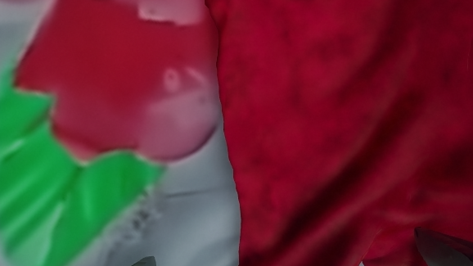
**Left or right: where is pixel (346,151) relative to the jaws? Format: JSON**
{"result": "right"}

